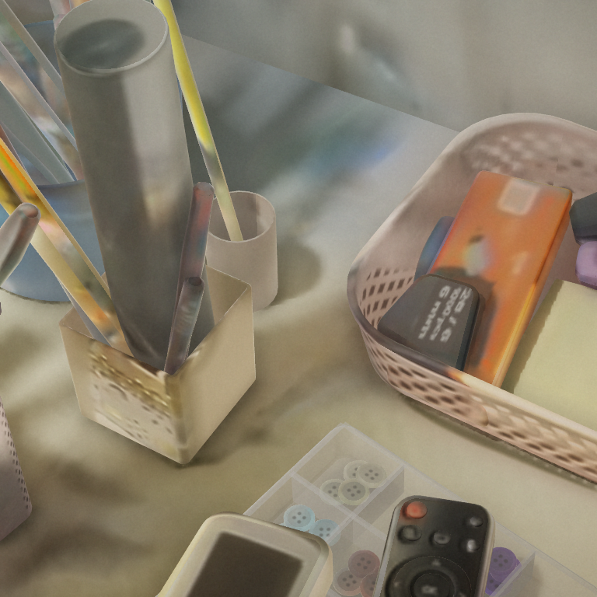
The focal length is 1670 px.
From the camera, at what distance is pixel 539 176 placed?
2.520ft

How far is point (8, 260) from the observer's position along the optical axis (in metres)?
0.54

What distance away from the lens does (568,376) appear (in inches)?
26.74

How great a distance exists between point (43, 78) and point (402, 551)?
24.3cm

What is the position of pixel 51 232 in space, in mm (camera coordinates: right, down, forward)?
(-92, -25, 622)

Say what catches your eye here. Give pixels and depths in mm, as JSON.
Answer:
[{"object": "thin yellow brush", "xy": [199, 116], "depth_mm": 674}, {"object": "pen cup", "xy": [127, 402], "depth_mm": 667}]

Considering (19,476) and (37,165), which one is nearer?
(19,476)

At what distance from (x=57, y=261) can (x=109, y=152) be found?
0.08 m

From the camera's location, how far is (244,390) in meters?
0.70

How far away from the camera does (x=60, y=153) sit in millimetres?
692

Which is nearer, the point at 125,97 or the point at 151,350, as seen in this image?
the point at 125,97

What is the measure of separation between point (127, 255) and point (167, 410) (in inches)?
2.96

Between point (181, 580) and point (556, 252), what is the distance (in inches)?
9.36

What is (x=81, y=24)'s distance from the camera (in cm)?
55.5

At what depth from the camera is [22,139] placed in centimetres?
69.4

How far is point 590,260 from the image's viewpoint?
706 mm

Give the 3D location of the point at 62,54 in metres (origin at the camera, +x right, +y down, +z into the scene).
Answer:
(-0.077, -0.080, 0.546)

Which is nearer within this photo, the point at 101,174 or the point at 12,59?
the point at 101,174
